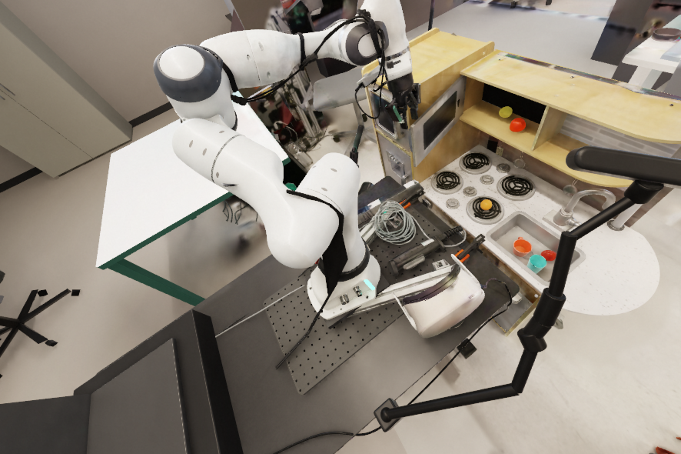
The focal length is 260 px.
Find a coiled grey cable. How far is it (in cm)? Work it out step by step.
Location: (383, 208)
Endpoints: (380, 238), (406, 212)
Apparent size = √((406 − 380)² + (238 − 212)²) = 37 px
Actual size ≈ 12.6 cm
Distance from the camera = focal length × actual size / apparent size = 260 × 12.6 / 37 = 88.5 cm
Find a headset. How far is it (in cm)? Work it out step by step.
Location: (459, 302)
Endpoints: (407, 318), (474, 276)
Apparent size = √((474 − 407)² + (318 − 276)²) = 79 px
Actual size ≈ 18.5 cm
Distance from the camera = focal length × actual size / apparent size = 260 × 18.5 / 79 = 60.9 cm
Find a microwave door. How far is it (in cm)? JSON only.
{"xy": [424, 132], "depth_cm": 86.8}
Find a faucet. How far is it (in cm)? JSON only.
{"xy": [609, 202], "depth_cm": 77.4}
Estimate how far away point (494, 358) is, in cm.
119.2
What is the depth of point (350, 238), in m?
0.577
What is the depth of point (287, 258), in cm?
44.3
